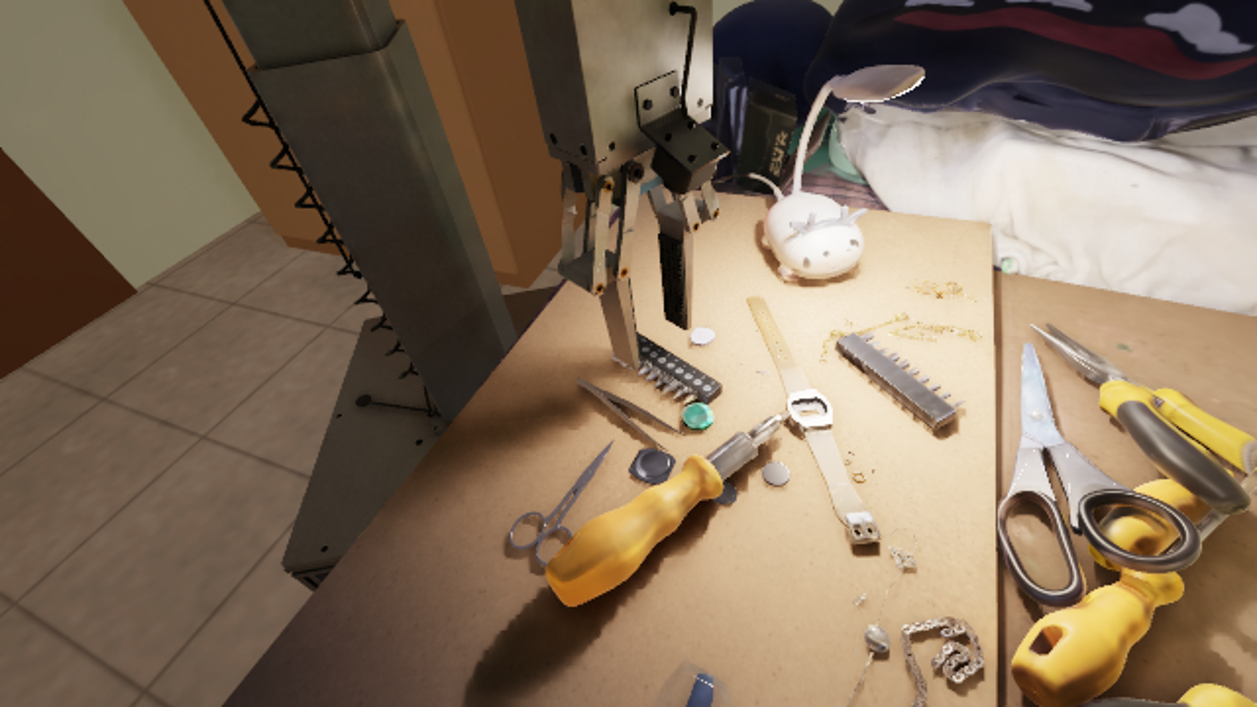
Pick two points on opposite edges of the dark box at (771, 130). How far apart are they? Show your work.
Physical span ≈ 5.0 cm
Opposite edges: (744, 127), (793, 133)
Span in the image = √((793 − 744)² + (133 − 127)²) = 49 px
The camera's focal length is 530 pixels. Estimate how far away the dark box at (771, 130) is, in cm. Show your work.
Distance from the camera = focal length × physical span ÷ span in the image = 530 × 5.0 ÷ 49 = 54.1 cm
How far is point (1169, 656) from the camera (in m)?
0.25
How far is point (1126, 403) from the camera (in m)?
0.32
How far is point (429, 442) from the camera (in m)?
0.89
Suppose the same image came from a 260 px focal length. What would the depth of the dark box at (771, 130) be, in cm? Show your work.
Distance from the camera = focal length × physical span ÷ span in the image = 260 × 5.0 ÷ 49 = 26.5 cm
